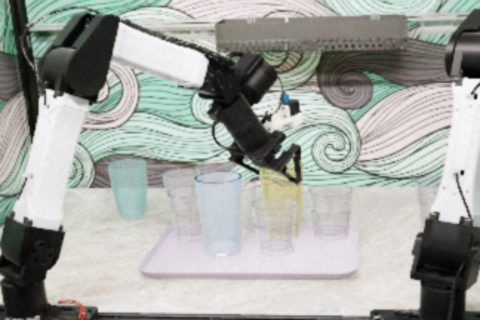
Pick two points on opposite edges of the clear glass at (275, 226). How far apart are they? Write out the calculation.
Real size ≈ 7.3 cm
Edges: (255, 226), (296, 226)
Size in the image = 296 − 255 = 41 px
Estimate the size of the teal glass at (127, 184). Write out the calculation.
Real size ≈ 13.3 cm
Edges: (127, 158), (127, 218)
Size in the image = 218 − 158 = 60 px
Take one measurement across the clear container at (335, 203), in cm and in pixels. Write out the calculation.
Real size ≈ 7.3 cm
Edges: (311, 211), (350, 211)
Size in the image = 350 − 311 = 39 px
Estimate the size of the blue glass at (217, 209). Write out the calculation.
Real size ≈ 15.8 cm
Edges: (217, 170), (217, 256)
Size in the image = 256 − 170 = 86 px
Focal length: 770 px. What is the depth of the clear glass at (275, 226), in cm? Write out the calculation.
Depth = focal length × real size ÷ size in the image = 770 × 7.3 ÷ 41 = 137.1 cm
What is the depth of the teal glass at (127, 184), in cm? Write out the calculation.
Depth = focal length × real size ÷ size in the image = 770 × 13.3 ÷ 60 = 170.7 cm
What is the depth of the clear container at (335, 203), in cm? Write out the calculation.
Depth = focal length × real size ÷ size in the image = 770 × 7.3 ÷ 39 = 144.1 cm
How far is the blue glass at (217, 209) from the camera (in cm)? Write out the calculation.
Depth = focal length × real size ÷ size in the image = 770 × 15.8 ÷ 86 = 141.5 cm
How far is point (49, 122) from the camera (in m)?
1.089
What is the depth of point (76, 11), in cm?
178.3
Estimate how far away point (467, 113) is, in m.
1.025
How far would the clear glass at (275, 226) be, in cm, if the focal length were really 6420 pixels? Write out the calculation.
Depth = focal length × real size ÷ size in the image = 6420 × 7.3 ÷ 41 = 1143.1 cm
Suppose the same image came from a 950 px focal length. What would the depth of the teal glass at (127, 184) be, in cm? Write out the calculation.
Depth = focal length × real size ÷ size in the image = 950 × 13.3 ÷ 60 = 210.6 cm
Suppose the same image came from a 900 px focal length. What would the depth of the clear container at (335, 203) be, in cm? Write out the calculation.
Depth = focal length × real size ÷ size in the image = 900 × 7.3 ÷ 39 = 168.5 cm
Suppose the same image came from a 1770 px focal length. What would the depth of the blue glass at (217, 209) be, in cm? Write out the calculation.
Depth = focal length × real size ÷ size in the image = 1770 × 15.8 ÷ 86 = 325.2 cm
